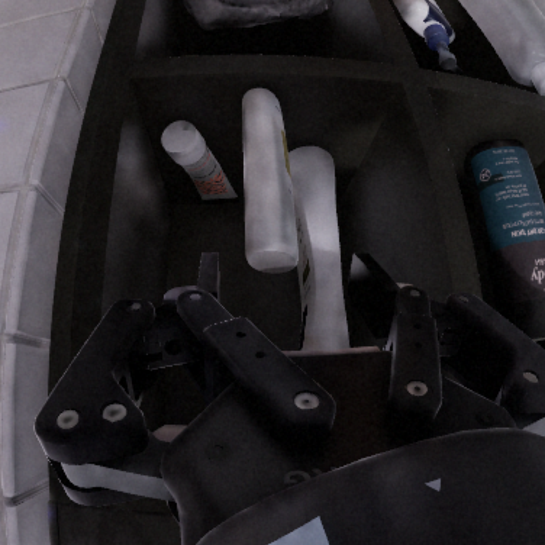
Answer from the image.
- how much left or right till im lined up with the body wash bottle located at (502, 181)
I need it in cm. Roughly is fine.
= 21 right
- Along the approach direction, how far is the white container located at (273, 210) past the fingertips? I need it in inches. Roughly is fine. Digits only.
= 2
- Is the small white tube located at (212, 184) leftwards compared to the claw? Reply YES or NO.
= YES
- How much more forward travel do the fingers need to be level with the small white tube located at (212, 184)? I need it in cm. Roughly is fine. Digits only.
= 18
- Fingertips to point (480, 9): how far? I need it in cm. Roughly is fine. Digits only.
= 38
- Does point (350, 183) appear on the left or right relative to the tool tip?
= right
